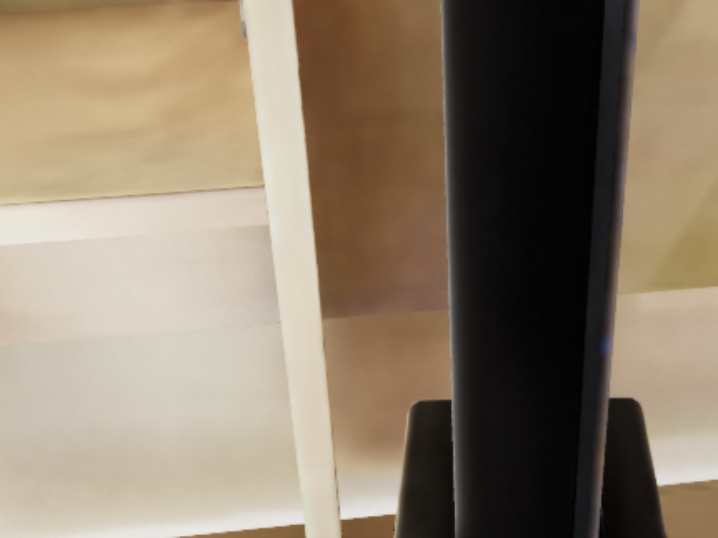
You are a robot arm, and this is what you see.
What is the depth value of the spot at pixel (227,170)? I need it in cm. Format: JSON
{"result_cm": 47}
Should the hand be moved left or right to match up with the spot at pixel (227,170)? Format: JSON
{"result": "left"}
How far do I shift left or right to line up with the spot at pixel (282,272)? I need it in cm. Format: JSON Use signs: + is left.
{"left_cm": 9}
Tell me the along-axis distance from the gripper's tips to the spot at pixel (282,272). I need it in cm. Format: JSON
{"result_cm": 32}
